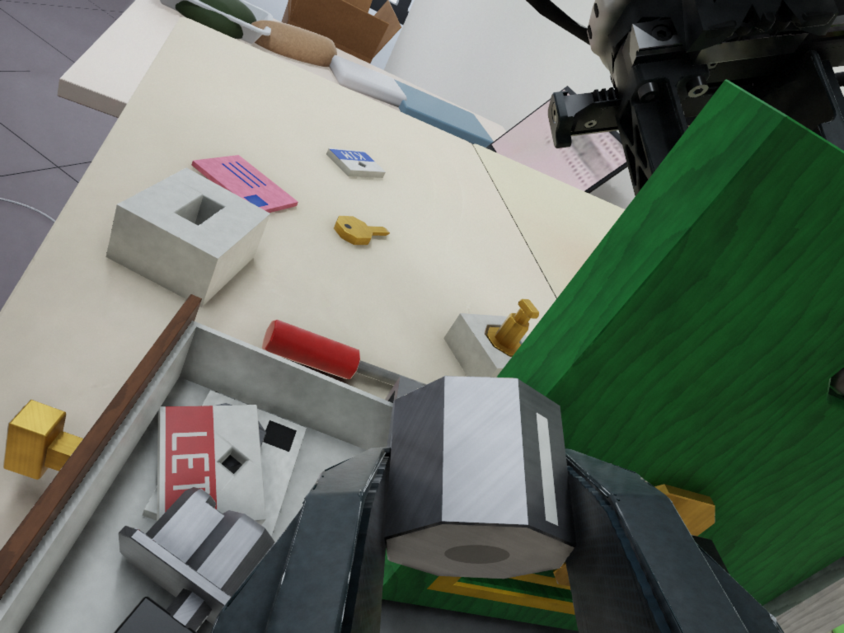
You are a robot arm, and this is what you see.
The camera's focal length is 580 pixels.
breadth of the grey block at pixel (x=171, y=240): 7.4 cm
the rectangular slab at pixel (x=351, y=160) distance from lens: 54.0 cm
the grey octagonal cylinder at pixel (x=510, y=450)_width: 2.8 cm
